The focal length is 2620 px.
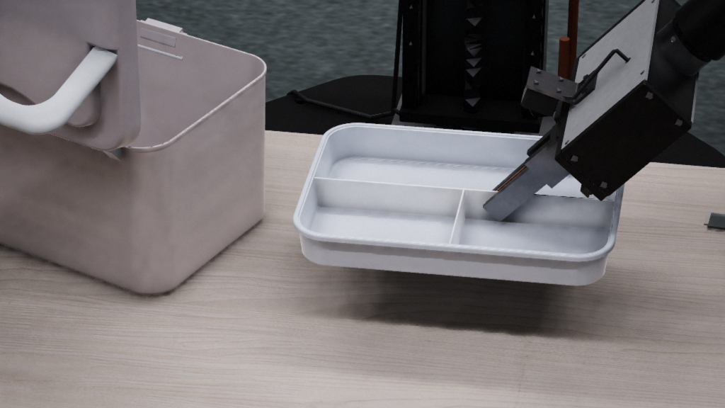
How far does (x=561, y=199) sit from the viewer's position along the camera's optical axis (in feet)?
5.891

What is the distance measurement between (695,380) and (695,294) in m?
0.106

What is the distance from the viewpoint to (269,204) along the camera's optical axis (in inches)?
76.82

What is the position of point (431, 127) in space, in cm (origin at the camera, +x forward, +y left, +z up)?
(265.4, -7.0, 7.8)

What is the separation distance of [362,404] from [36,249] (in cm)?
29.4

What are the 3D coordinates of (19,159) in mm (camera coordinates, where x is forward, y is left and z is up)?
(1842, 241, 32)

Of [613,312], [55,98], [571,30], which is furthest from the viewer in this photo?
[571,30]

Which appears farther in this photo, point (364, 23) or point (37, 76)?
point (364, 23)

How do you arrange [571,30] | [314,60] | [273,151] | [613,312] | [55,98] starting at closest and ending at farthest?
[55,98] < [613,312] < [273,151] < [571,30] < [314,60]

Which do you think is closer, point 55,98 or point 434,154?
point 55,98

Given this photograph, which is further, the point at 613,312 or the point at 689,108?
the point at 613,312

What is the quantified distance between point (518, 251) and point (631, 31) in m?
0.168

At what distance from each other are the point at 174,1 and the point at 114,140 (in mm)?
1904

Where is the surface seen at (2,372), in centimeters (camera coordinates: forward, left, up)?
(176.3, 24.3, -11.4)

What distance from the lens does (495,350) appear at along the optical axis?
1.785 m

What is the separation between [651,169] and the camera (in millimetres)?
1994

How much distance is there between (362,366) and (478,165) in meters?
0.193

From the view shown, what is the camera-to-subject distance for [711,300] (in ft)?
6.031

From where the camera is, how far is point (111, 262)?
6.040ft

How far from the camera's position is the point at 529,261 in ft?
5.695

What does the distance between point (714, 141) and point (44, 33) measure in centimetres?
170.0

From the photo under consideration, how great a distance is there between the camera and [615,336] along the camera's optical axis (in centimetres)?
180.0

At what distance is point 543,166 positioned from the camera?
177.3cm
